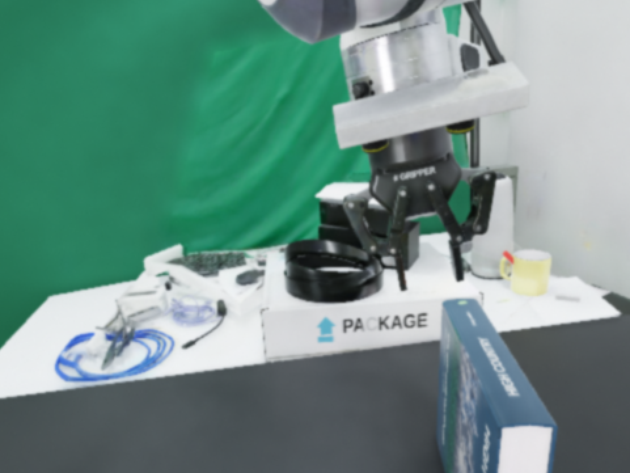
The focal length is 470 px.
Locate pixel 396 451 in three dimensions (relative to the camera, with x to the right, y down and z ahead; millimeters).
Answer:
(110, 290, 623)

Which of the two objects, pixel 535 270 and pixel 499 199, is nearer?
pixel 535 270

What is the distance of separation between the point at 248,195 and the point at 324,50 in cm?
46.9

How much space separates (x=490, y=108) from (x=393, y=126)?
6.6 centimetres

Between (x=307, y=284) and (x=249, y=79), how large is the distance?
0.741 metres

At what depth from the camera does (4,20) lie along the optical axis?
45.64 inches

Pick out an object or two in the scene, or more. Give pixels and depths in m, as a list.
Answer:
- blue book [502,456]: 0.370 m
- blue cable coil [140,366]: 0.898 m
- black keyboard [231,260]: 1.373 m
- yellow mug [528,261]: 1.098 m
- black round band [295,274]: 0.917 m

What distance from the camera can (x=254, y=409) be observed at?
2.393 feet

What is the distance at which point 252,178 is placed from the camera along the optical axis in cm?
141.9

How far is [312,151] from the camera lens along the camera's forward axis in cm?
145.4

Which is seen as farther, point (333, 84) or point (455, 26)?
point (455, 26)

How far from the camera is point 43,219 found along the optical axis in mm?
1273

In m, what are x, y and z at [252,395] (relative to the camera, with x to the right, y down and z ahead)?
(-0.105, 0.264, 0.767)

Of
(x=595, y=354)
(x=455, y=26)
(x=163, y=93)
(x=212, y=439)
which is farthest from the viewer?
(x=455, y=26)

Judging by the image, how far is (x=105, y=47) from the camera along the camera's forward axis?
123.3cm

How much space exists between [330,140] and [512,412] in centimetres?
119.0

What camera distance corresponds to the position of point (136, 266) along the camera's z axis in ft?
4.594

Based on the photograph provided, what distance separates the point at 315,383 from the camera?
2.592 ft
